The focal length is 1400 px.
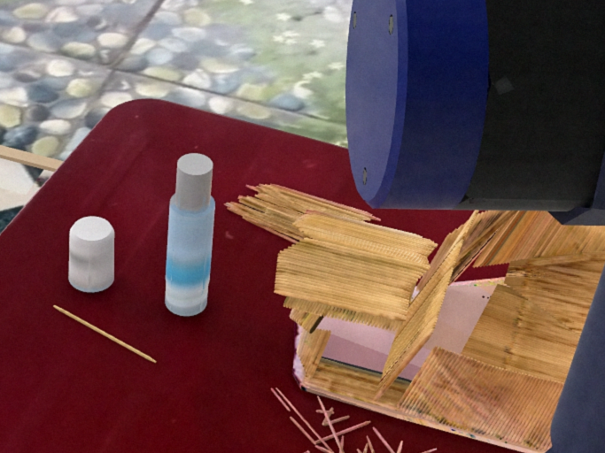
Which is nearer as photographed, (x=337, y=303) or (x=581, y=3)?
(x=581, y=3)

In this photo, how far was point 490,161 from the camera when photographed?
26.4 cm

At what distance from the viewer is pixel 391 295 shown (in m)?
0.64

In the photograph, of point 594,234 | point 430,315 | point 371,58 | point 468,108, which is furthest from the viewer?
point 594,234

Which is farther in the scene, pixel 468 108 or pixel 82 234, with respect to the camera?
pixel 82 234

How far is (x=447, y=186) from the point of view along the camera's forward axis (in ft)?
0.88

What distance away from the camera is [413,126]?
0.26m

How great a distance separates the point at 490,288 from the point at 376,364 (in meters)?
0.09

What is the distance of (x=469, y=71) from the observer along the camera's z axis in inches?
10.10

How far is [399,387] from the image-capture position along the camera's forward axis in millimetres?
660

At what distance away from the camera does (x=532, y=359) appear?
0.68 m

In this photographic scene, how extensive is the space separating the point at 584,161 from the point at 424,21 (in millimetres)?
41

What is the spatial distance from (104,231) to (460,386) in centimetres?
18.9

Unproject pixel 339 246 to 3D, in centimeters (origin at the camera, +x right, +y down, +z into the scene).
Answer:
(1.7, 0.9, 64.5)

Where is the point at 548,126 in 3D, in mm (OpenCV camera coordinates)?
(46, -19, 261)

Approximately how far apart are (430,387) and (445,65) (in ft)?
1.29

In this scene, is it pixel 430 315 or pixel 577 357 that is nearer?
pixel 577 357

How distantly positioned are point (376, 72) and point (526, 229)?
1.468ft

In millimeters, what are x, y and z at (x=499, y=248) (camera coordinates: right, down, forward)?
(100, 11, 712)

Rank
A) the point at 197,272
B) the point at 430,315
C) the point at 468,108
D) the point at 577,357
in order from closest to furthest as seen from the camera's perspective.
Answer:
the point at 468,108
the point at 577,357
the point at 430,315
the point at 197,272

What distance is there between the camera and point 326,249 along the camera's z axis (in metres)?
0.65

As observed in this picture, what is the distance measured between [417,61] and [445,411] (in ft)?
1.34

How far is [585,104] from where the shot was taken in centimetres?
26.1
